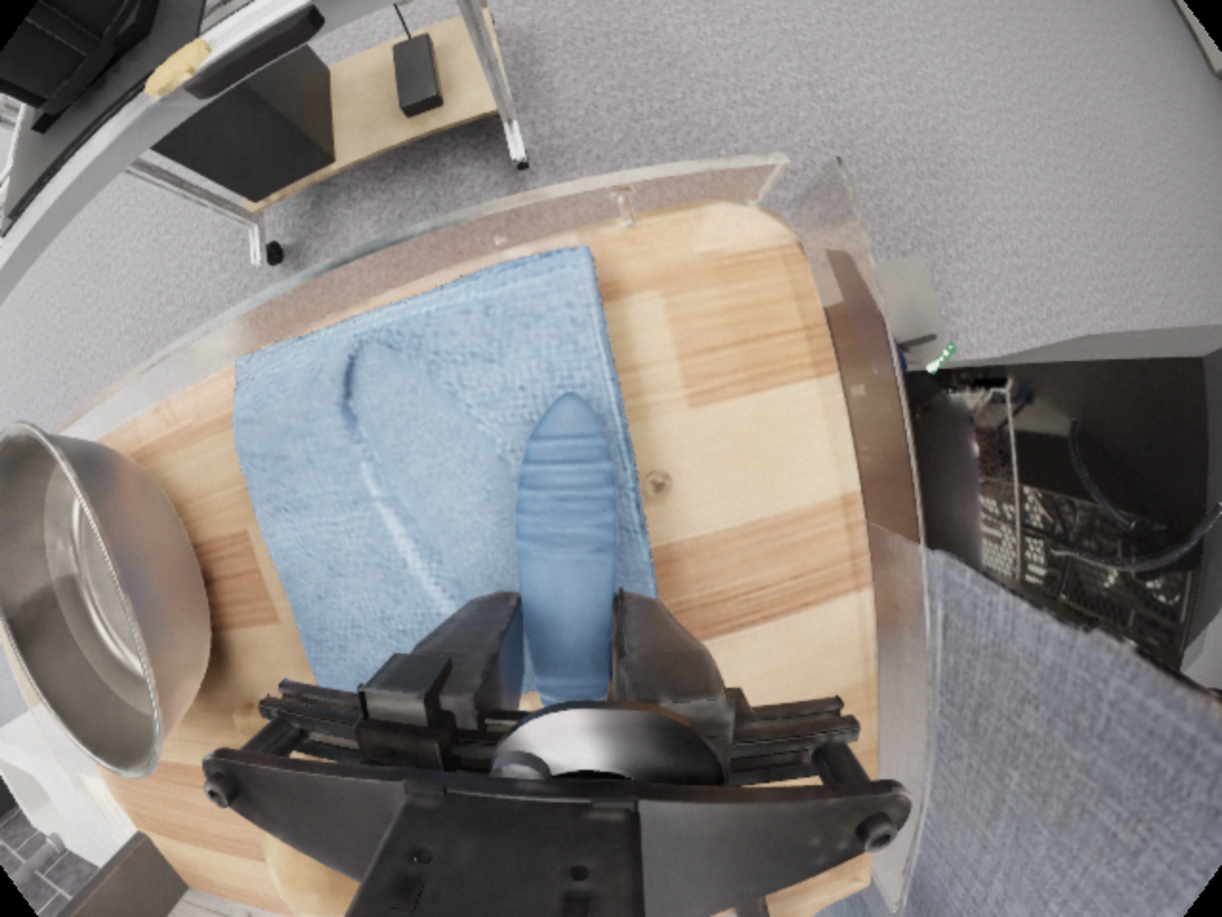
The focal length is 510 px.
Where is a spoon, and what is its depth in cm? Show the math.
Position in the image: (568, 446)
Endpoints: (515, 549), (616, 549)
Size in the image = 616 - 515 = 101 px
Actual size ~ 2.2 cm
Depth = focal length * actual size / size in the image = 510 * 2.2 / 101 = 11.1 cm
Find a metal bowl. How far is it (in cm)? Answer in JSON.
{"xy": [130, 675], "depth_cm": 12.5}
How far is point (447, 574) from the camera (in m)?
0.12
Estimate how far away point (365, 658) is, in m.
0.12
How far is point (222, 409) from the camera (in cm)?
12.0
